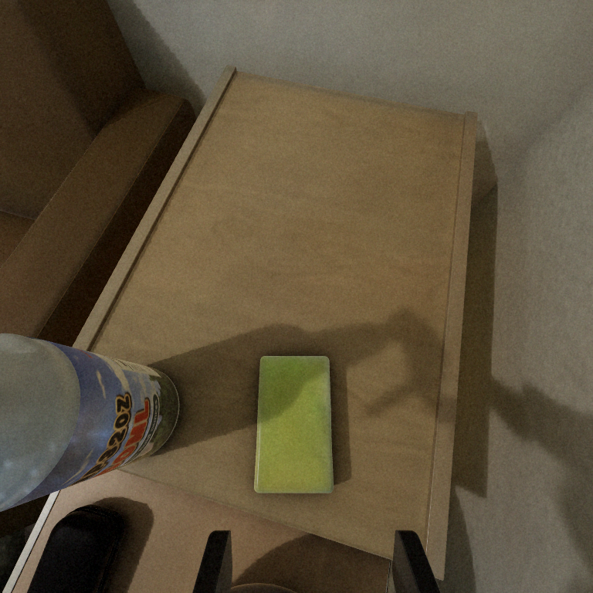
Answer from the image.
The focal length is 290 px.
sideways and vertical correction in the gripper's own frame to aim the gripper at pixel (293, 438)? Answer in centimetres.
The alignment correction needed for pixel (293, 438) in the gripper's own frame is 0.8 centimetres left and 6.3 centimetres down.
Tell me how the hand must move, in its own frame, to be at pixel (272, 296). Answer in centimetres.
Go 3.3 centimetres left, 4.7 centimetres up and 23.2 centimetres forward.
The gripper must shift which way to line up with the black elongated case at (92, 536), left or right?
I'd say left.
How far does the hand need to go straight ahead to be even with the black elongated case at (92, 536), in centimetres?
Something like 12.0 centimetres.
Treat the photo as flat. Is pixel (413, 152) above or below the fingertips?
In the photo, pixel (413, 152) is above the fingertips.
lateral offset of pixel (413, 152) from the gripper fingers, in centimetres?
Roughly 15.7 centimetres right.
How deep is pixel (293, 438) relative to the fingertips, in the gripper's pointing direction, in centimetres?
13.8 centimetres in the pointing direction.
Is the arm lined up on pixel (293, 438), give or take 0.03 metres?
no
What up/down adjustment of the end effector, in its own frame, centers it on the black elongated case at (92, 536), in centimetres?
Go 14.4 centimetres down.
